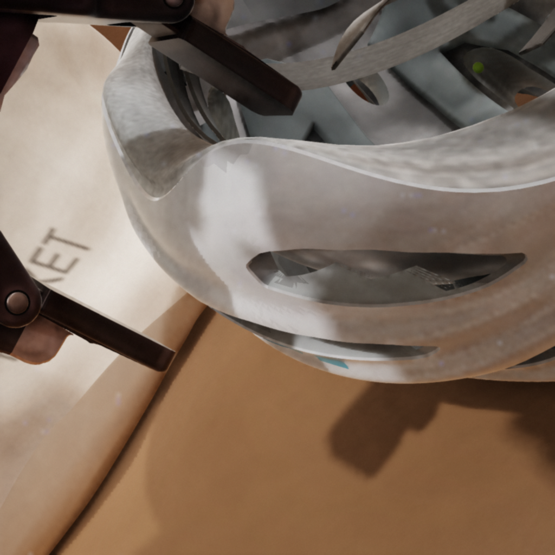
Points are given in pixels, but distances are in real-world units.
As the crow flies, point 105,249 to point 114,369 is 2.3 in.
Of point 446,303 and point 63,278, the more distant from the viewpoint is point 63,278.
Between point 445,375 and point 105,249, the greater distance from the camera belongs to point 105,249.
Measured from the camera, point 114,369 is 18.0 in away.
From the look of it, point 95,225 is 18.9 in from the camera.
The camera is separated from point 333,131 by 15.6 in.
